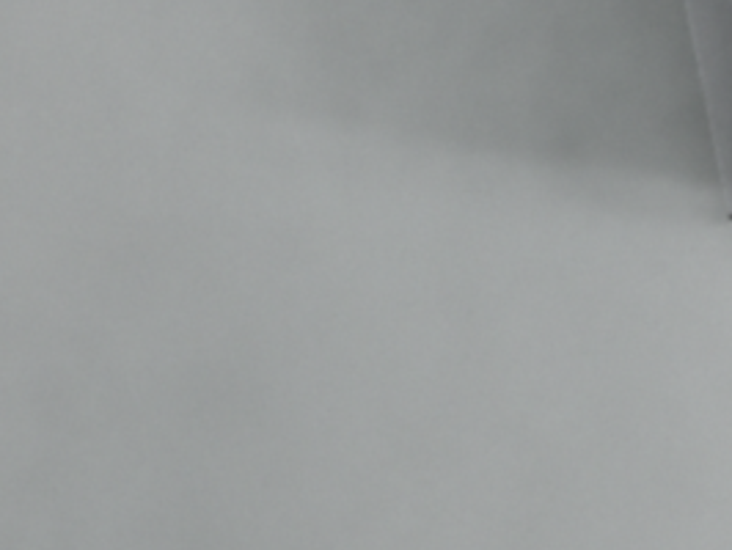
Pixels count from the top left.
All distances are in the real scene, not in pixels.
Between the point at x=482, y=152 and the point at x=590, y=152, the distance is twenty millimetres.
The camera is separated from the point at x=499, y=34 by two hundred ninety-nine millimetres.
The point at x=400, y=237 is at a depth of two hundred ninety-two millimetres.
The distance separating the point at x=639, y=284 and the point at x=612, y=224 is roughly twelve millimetres.
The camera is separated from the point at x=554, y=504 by two hundred ninety-three millimetres.
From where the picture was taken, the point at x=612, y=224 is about three hundred millimetres away.
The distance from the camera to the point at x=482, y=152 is two hundred ninety-six millimetres.
